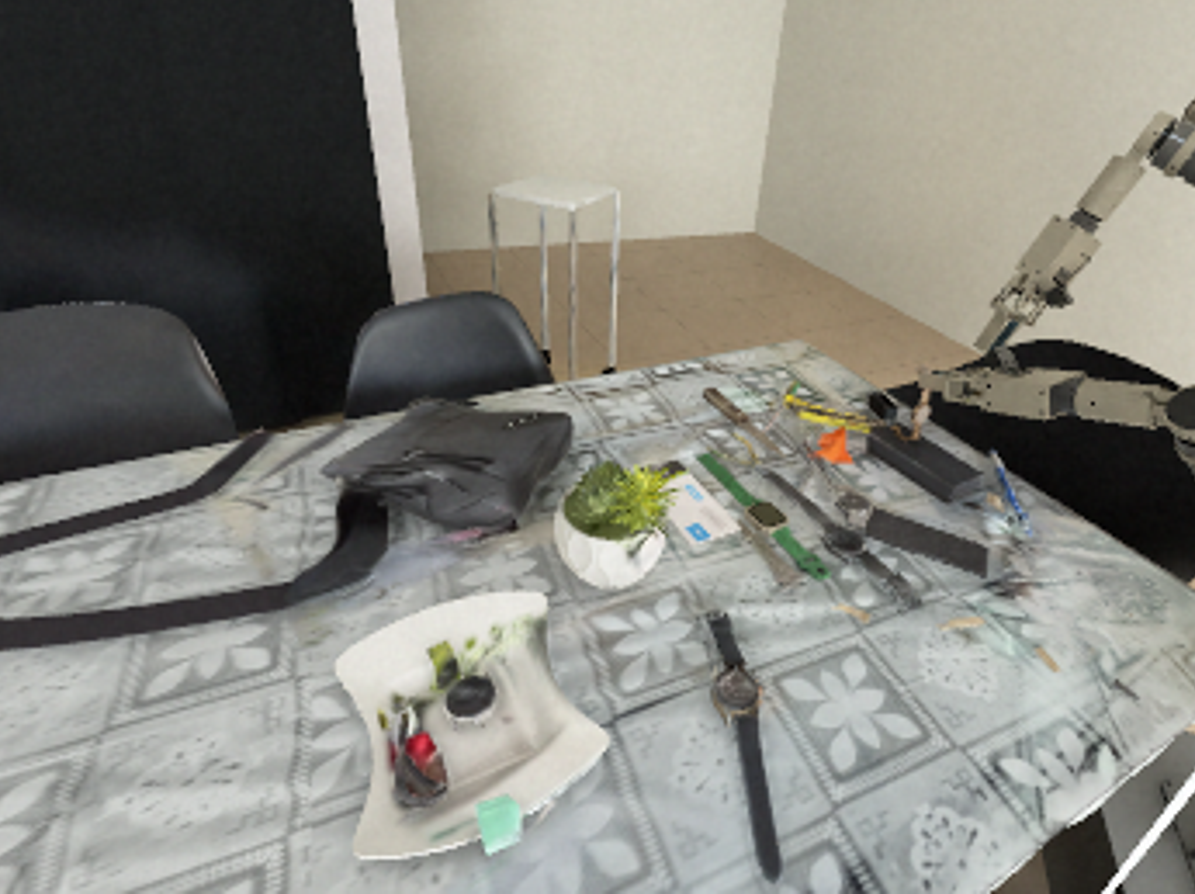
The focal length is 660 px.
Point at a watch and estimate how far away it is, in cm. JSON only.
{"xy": [746, 694], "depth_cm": 60.3}
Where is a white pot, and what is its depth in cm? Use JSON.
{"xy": [618, 521], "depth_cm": 66.3}
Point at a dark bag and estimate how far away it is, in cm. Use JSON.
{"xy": [514, 452], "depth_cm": 79.7}
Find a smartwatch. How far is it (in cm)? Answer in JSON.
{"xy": [774, 528], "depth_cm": 81.1}
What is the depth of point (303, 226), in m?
2.04
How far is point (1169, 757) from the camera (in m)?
1.15
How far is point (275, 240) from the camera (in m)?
2.02
